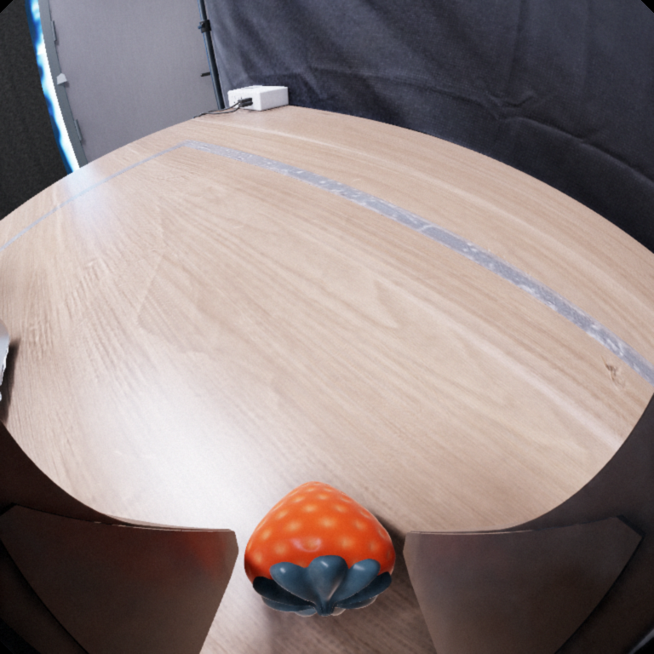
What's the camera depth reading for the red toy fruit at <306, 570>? ~6.3 centimetres
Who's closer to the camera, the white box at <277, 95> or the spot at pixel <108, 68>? the white box at <277, 95>
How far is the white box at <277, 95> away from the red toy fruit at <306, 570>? ~72.2 centimetres
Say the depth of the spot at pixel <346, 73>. ~42.8 centimetres
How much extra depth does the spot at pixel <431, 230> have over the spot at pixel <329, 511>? ~15.4 centimetres
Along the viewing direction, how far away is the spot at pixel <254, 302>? ~18.1 centimetres
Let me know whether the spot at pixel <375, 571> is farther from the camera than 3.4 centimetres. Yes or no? yes
